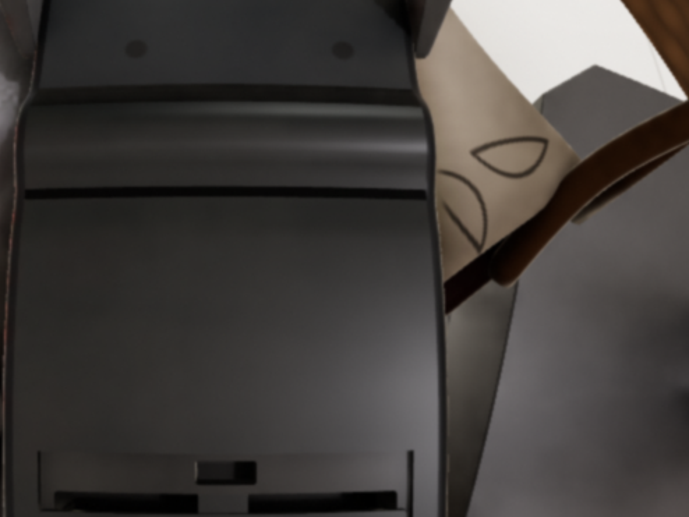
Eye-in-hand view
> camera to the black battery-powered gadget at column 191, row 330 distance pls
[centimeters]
approximately 11.1 cm
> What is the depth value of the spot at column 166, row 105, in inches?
approximately 4.7 in
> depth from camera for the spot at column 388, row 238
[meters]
approximately 0.121 m
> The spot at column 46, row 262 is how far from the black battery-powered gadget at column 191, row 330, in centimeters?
approximately 2.7 cm
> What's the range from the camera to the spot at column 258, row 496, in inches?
approximately 4.9 in
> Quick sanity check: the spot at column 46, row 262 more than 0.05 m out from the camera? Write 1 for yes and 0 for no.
1
